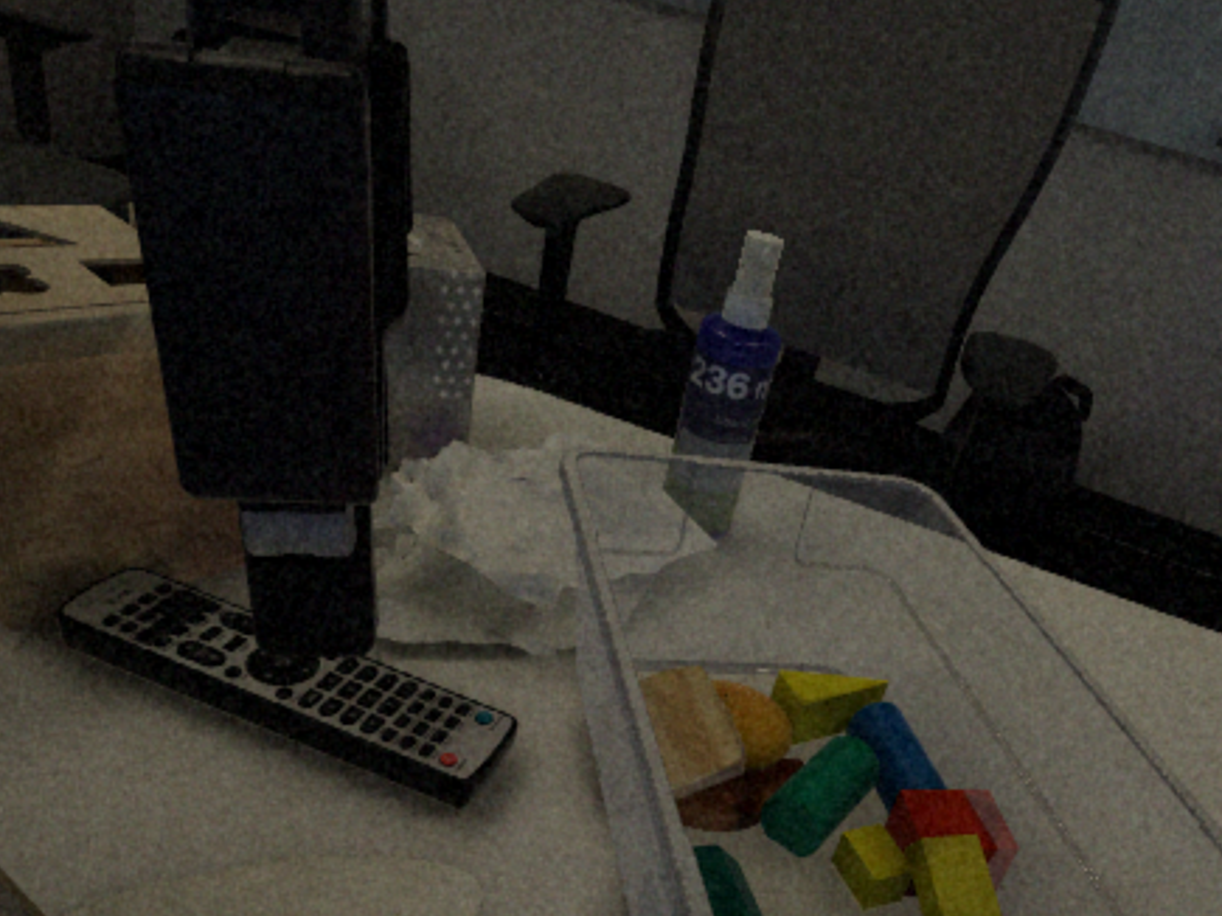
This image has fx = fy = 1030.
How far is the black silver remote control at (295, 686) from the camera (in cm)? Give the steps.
Physical size: about 20.9 cm
Opposite edges: (70, 596), (499, 768)
Apparent size = sqrt((499 - 70)^2 + (768 - 596)^2) = 462 px
Distance = focal length * physical size / apparent size = 1030 * 20.9 / 462 = 46.6 cm
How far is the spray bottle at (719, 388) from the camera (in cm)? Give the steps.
Physical size: about 4.9 cm
Opposite edges: (688, 381), (766, 400)
Apparent size = sqrt((766 - 688)^2 + (400 - 381)^2) = 80 px
Distance = focal length * physical size / apparent size = 1030 * 4.9 / 80 = 63.1 cm
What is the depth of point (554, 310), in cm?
132.9
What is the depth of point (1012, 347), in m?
1.302
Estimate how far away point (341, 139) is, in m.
0.123
